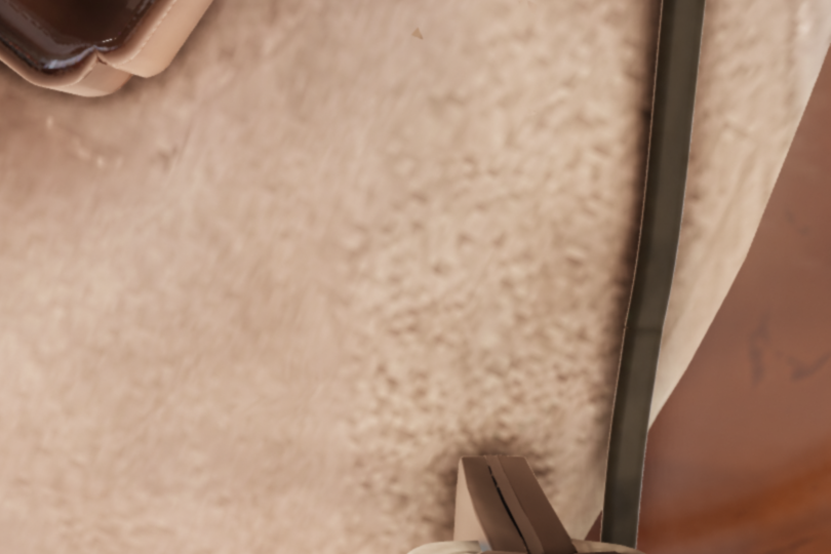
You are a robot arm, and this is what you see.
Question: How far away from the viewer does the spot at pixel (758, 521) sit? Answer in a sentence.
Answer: I'd say 18.8 cm.

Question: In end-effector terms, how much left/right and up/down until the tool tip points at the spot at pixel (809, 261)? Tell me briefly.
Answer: Just 5.4 cm to the right and 4.0 cm up.

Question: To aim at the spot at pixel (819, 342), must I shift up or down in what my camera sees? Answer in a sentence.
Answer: The gripper should go up.

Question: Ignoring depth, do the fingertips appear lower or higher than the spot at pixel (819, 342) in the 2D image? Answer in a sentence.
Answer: In the 2D image, the fingertips appear lower than the spot at pixel (819, 342).

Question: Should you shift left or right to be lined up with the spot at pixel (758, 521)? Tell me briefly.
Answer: right

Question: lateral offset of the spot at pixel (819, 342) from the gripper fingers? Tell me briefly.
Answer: Just about 5.8 cm to the right.

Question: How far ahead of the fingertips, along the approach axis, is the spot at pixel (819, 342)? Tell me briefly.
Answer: Around 1.3 cm forward.

